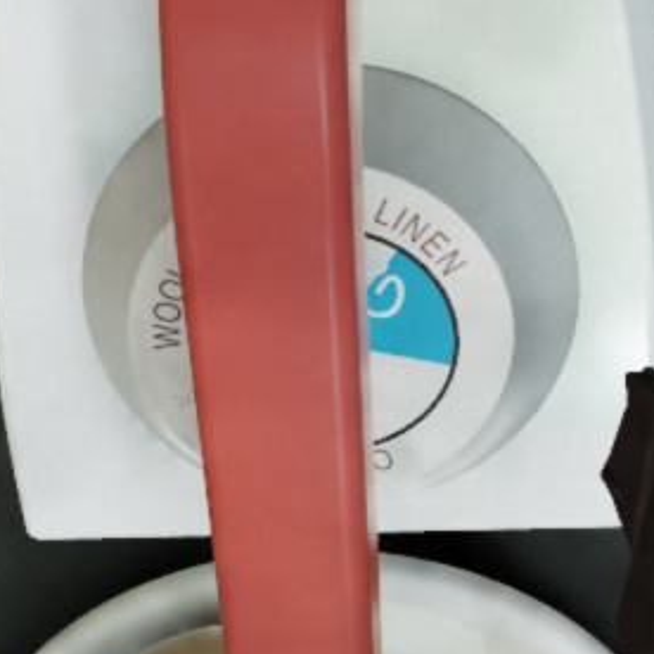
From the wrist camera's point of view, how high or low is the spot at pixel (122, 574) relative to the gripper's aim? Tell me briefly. It's 63 mm down.
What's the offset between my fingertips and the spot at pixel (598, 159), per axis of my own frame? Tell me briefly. The fingertips need to go 26 mm right, 6 mm up and 34 mm forward.
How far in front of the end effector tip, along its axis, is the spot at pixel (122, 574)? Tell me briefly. 59 mm.
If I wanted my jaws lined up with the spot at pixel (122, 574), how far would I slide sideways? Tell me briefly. Should be 29 mm left.
